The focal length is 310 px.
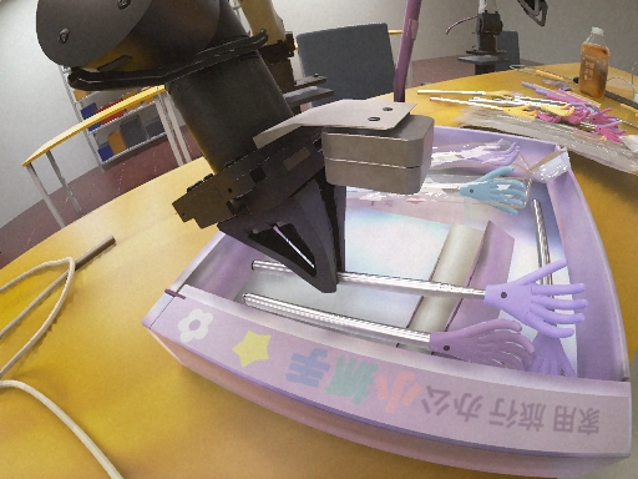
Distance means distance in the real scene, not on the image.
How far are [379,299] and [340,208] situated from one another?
0.073m

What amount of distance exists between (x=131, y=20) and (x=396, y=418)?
0.163m

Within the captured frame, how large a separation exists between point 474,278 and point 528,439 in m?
0.131

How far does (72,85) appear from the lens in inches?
2.92

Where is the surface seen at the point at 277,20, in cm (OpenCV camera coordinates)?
(-7.4, -38.9, 45.5)

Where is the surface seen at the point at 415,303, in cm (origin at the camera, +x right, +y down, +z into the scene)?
(6.7, 4.4, 20.5)

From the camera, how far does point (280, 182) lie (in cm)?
13.6

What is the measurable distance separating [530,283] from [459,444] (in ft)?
0.335

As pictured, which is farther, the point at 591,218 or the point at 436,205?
the point at 436,205

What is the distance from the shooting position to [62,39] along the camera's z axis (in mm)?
62

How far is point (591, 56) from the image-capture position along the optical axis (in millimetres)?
489

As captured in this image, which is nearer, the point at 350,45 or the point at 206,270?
the point at 206,270

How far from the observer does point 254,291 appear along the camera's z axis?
240 mm

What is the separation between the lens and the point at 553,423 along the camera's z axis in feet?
0.273

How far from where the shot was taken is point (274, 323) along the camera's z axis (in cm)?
15.1

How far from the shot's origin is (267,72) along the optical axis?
15.0cm

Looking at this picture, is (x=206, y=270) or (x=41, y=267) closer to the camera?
(x=206, y=270)
